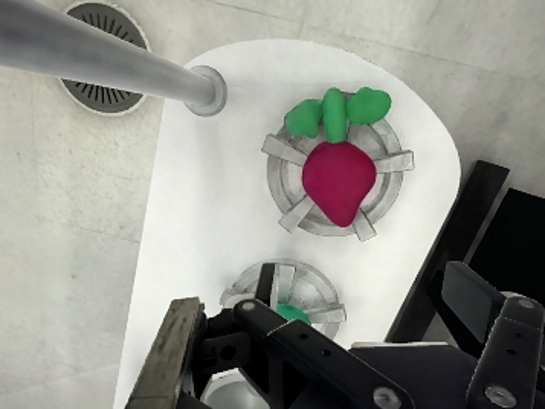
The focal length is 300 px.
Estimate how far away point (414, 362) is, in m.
0.086
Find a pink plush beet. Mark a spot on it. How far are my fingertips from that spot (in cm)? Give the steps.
Where the fingertips would meet: pixel (354, 267), depth ≈ 16.9 cm
Pink plush beet: pixel (330, 188), depth ≈ 24.3 cm
Ahead = object depth - fingertip depth = 24.3 - 16.9 = 7.4 cm
Right of the fingertips ≈ -0.5 cm
Down from the fingertips ≈ -5.2 cm
Straight-line distance = √(ahead² + right² + down²) = √(7.4² + (-0.5)² + (-5.2)²) = 9.1 cm
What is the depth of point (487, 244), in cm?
73.4
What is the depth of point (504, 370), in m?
0.075
